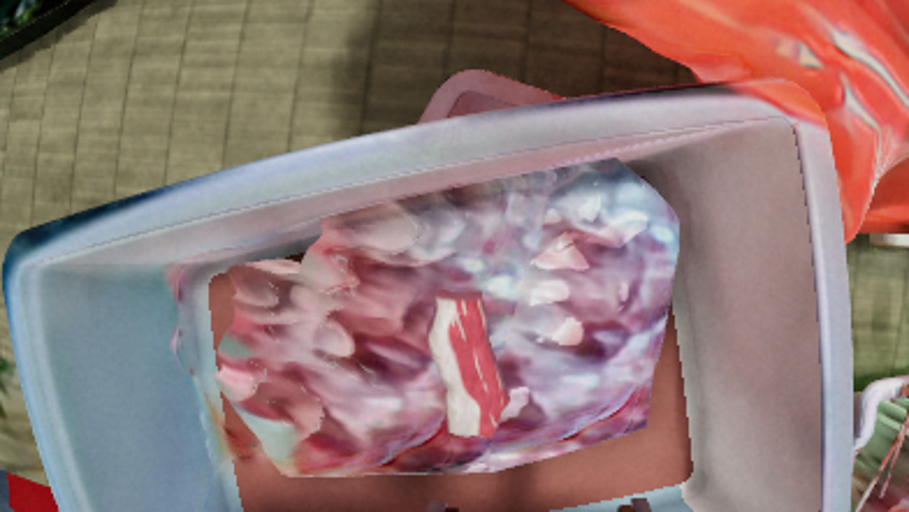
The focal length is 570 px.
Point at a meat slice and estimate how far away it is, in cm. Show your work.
Location: (455, 337)
Edges: (438, 369), (496, 356)
Size in the image = √((496 − 438)² + (369 − 356)²) = 59 px
Real size ≈ 2.0 cm
Distance from the camera = focal length × real size / size in the image = 570 × 2.0 / 59 = 19.3 cm
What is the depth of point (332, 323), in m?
0.20
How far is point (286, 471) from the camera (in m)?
0.21
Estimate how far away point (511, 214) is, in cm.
18.4
